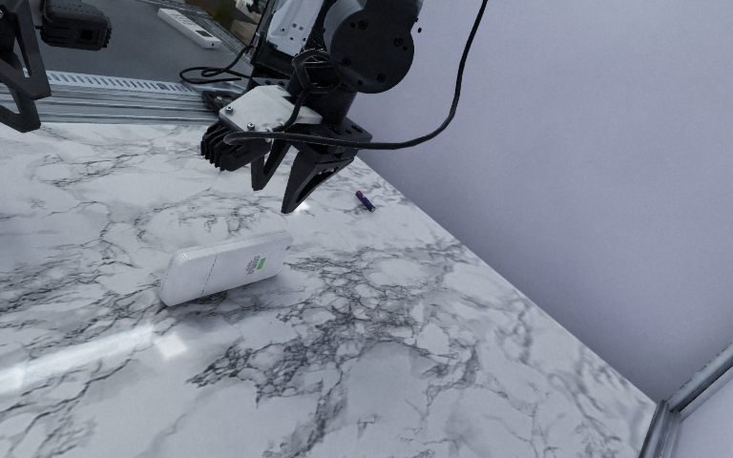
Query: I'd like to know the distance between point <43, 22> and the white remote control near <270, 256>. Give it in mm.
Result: 274 millimeters
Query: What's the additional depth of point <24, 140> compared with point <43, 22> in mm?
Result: 139 millimeters
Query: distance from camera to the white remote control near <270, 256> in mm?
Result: 532 millimeters
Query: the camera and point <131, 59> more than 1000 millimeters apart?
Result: no
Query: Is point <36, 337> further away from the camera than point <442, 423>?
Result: no
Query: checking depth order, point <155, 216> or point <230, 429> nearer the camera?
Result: point <230, 429>
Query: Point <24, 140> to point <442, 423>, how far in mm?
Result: 521 millimeters
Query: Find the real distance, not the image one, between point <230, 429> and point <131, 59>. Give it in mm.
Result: 687 millimeters
